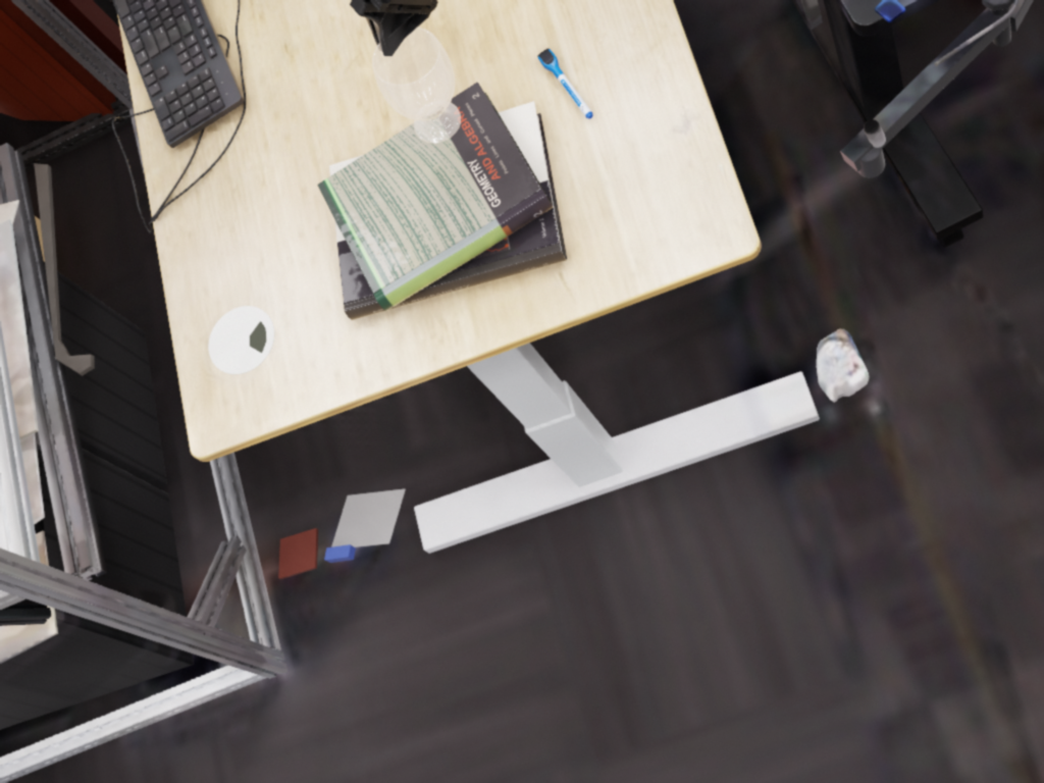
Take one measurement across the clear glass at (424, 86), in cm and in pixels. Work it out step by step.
True span ≈ 8.2 cm
Edge pixels: (387, 102), (454, 74)
Apparent span = sqrt((454 - 387)^2 + (102 - 74)^2) = 73 px
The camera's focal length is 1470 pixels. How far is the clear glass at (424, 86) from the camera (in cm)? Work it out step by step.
Depth = focal length * true span / apparent span = 1470 * 8.2 / 73 = 165.1 cm
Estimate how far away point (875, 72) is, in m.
2.32
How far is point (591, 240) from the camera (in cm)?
178.2
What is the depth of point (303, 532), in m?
2.60
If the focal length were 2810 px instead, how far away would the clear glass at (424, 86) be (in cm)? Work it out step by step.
Depth = focal length * true span / apparent span = 2810 * 8.2 / 73 = 315.6 cm
